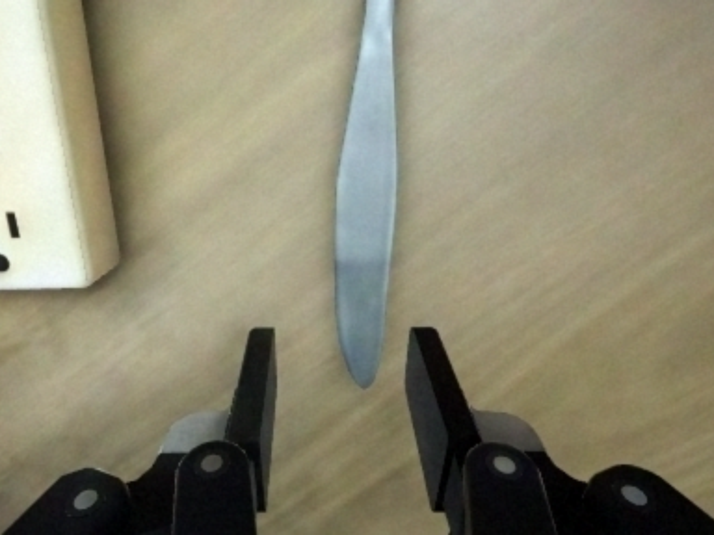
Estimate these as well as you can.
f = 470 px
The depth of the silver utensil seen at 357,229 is 0.157 m.
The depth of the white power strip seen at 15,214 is 0.122 m.
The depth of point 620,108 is 0.155 m.
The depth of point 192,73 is 0.140 m.
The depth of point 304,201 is 0.155 m.
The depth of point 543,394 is 0.187 m.
